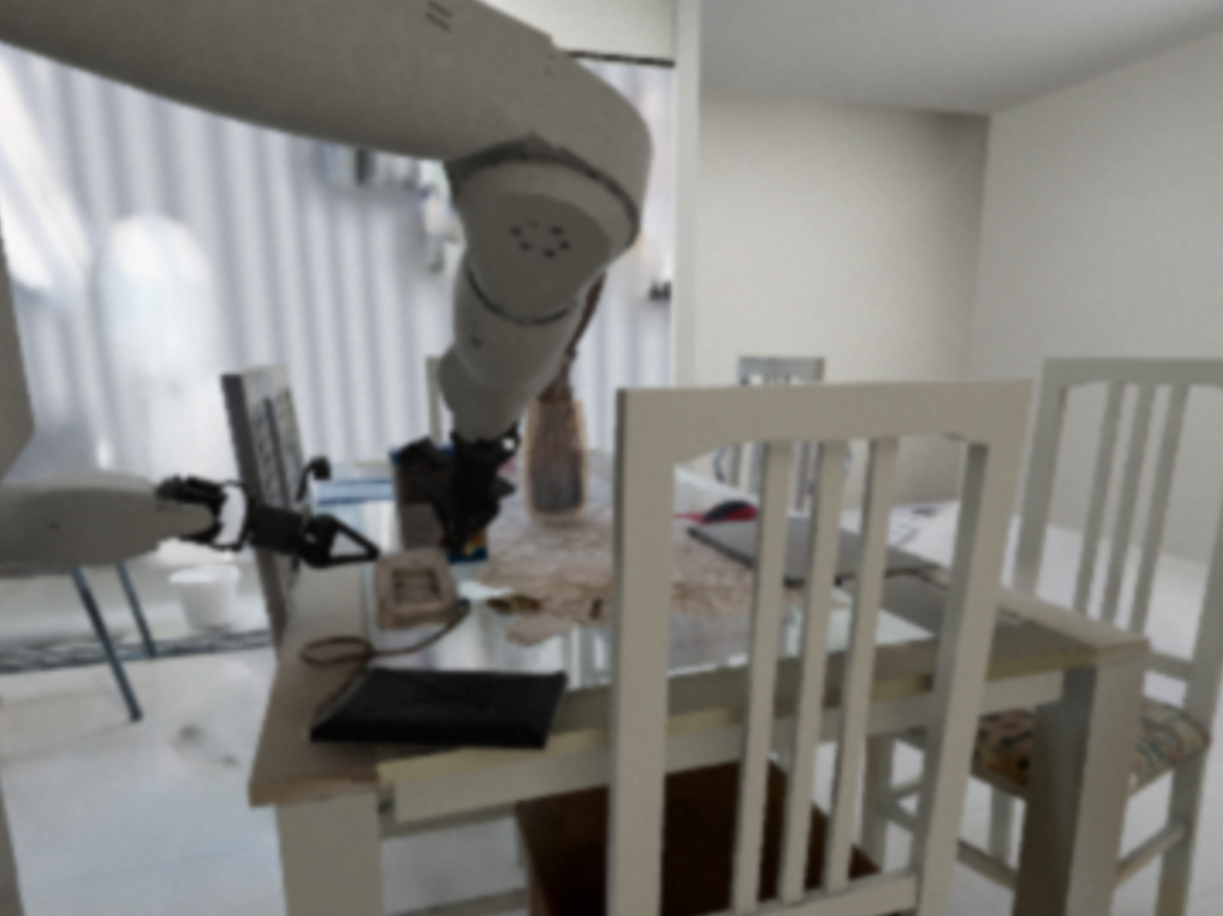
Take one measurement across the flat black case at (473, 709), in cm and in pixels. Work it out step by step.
Real size ≈ 20.5 cm
Edge pixels: (334, 706), (558, 711)
Apparent size = √((558 − 334)² + (711 − 706)²) = 224 px
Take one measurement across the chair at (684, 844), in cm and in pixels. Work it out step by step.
Real size ≈ 54.4 cm
Edge pixels: (518, 825), (953, 876)
Apparent size = √((953 − 518)² + (876 − 825)²) = 438 px
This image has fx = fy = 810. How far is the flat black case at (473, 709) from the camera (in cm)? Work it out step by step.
Depth = focal length × real size / apparent size = 810 × 20.5 / 224 = 74.1 cm
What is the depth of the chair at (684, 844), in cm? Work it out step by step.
Depth = focal length × real size / apparent size = 810 × 54.4 / 438 = 100.6 cm
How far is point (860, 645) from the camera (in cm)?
75.9
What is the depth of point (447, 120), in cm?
41.6
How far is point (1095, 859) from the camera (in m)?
0.992
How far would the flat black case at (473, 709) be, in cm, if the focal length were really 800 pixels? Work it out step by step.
Depth = focal length × real size / apparent size = 800 × 20.5 / 224 = 73.2 cm
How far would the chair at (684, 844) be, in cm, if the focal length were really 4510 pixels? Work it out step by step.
Depth = focal length × real size / apparent size = 4510 × 54.4 / 438 = 560.1 cm
